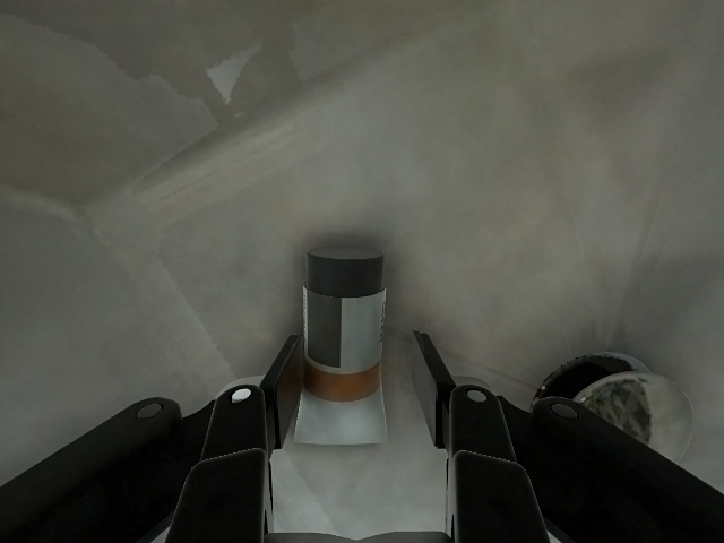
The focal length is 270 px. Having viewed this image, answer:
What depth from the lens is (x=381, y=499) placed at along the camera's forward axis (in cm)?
13.9

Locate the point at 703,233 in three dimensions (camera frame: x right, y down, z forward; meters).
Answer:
(0.150, -0.017, 0.117)

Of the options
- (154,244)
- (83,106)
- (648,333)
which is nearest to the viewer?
(83,106)

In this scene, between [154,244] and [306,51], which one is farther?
[154,244]

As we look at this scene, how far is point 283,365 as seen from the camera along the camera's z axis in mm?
85

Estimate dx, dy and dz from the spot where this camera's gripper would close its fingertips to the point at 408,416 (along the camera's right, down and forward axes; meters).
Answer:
(0.024, 0.036, 0.016)

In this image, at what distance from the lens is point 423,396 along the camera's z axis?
0.092 meters

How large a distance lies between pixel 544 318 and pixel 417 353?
70 millimetres

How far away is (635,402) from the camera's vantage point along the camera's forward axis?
0.115 metres

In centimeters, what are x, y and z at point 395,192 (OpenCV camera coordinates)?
(1.3, -3.1, 10.6)

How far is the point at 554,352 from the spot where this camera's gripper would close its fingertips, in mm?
97

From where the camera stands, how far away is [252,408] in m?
0.062

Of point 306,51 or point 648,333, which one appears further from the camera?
point 648,333

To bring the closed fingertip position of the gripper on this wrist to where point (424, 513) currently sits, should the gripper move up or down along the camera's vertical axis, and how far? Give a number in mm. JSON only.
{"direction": "down", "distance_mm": 95}

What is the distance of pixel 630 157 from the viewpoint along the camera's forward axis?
4.29 inches

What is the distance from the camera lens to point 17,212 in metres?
0.088

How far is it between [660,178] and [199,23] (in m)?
0.175

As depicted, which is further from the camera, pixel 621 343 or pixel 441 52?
pixel 621 343

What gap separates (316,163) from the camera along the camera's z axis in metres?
0.102

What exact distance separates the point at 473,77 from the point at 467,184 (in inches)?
1.49

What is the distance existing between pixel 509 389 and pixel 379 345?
84 millimetres

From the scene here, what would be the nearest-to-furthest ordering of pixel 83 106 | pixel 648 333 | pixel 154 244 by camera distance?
pixel 83 106
pixel 154 244
pixel 648 333

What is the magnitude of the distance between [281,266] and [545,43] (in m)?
0.130

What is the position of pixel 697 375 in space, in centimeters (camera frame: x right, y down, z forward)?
(17.0, 5.2, 13.4)

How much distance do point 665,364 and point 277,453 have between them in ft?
0.650

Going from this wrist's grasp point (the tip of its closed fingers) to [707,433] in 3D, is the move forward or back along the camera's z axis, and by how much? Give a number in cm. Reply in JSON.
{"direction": "forward", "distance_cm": 2.7}

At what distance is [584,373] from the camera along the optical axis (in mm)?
133
